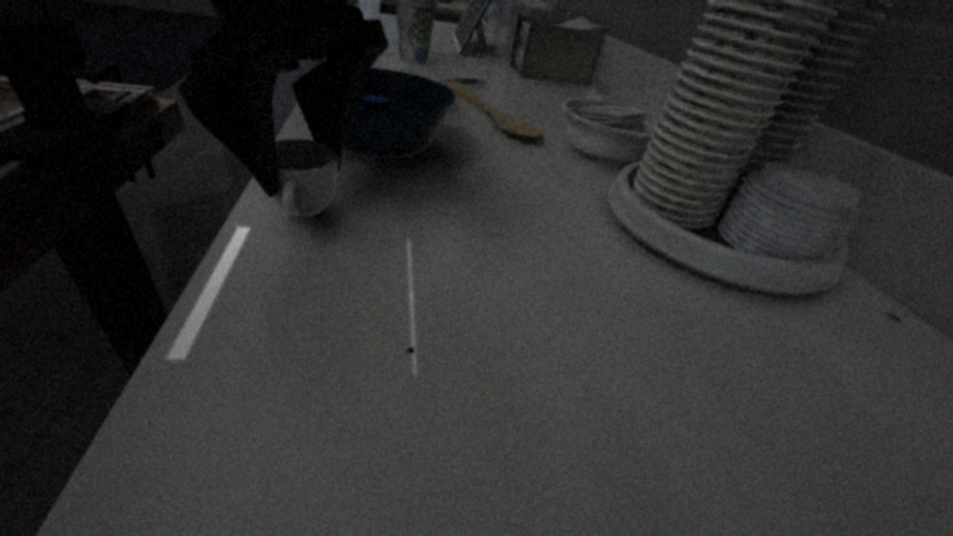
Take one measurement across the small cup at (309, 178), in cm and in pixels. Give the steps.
Real span ≈ 4.4 cm
Edges: (278, 175), (336, 181)
Span in pixels = √((336 − 278)² + (181 − 175)²) = 58 px
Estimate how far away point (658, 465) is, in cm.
21.2
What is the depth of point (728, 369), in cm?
27.4
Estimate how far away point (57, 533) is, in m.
0.155
